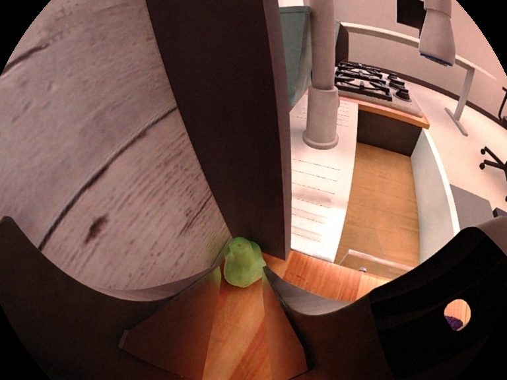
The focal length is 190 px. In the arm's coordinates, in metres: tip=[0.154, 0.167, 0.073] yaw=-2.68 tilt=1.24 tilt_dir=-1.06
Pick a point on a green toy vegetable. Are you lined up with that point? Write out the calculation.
Green toy vegetable: pixel (241, 264)
Going straight down, the gripper lands at: (244, 275)
Error right in the image ≈ 0.000 m
Error up in the image ≈ 0.006 m
Image right, in the arm's axes = (cos(yaw), sin(yaw)) = (cos(-2.68), sin(-2.68)) = (-0.895, -0.445)
Image up, in the arm's axes = (-sin(yaw), cos(yaw)) = (0.445, -0.895)
Move = error right × image right + error up × image up = 0.000 × (-0.895, -0.445) + 0.006 × (0.445, -0.895) = (0.003, -0.005) m
New position = tip + move = (0.154, 0.167) + (0.003, -0.005) = (0.157, 0.162) m
Length of the move = √(0.003² + (-0.005)²) = 0.006 m
Lined up (within 0.02 m)? 0.006 < 0.02, so yes
